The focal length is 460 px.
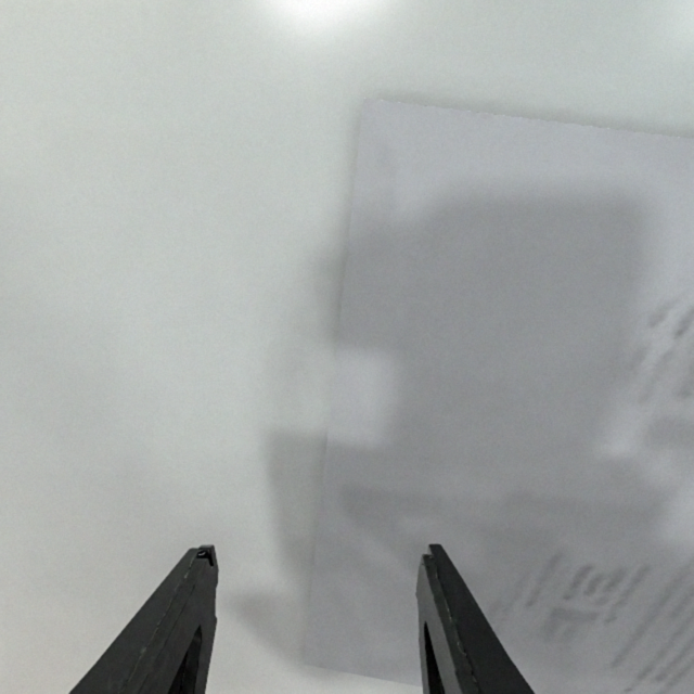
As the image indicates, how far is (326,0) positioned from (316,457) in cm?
10.5

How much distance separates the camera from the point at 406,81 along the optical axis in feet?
0.27

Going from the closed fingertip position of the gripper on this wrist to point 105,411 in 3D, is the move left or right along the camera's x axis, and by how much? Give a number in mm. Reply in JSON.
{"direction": "left", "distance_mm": 63}

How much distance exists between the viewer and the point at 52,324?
11.9cm

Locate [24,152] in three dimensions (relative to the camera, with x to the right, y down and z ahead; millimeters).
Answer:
(-68, -41, 96)

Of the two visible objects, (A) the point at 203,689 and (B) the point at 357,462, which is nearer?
(A) the point at 203,689

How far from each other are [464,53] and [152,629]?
0.360ft

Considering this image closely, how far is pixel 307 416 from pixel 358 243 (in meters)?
0.05

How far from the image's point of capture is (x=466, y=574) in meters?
0.15

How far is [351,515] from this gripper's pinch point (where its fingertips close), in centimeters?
3.9

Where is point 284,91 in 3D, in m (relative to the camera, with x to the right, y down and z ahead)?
(-0.011, -0.047, 0.084)

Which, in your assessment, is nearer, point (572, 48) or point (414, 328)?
point (572, 48)

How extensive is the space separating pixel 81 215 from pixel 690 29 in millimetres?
119

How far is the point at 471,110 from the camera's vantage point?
82 mm

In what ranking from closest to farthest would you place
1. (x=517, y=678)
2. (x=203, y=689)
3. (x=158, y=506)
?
1. (x=517, y=678)
2. (x=203, y=689)
3. (x=158, y=506)

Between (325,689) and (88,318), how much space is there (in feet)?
0.63

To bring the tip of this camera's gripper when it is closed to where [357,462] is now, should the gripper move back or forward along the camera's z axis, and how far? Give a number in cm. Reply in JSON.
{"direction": "forward", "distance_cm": 2.6}

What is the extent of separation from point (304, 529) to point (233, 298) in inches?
3.27

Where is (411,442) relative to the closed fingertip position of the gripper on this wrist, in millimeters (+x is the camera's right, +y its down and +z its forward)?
(24, -23, 20)

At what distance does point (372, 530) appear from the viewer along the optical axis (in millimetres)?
142

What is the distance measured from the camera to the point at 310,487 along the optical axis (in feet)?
0.46

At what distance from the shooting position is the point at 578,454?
0.12 metres

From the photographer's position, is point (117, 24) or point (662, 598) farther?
point (662, 598)

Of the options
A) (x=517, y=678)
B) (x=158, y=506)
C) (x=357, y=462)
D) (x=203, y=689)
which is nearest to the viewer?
(x=517, y=678)

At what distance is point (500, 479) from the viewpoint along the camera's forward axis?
0.12 metres

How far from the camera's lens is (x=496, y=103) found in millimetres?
81

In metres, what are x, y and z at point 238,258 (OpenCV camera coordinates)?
(-0.024, -0.020, 0.103)
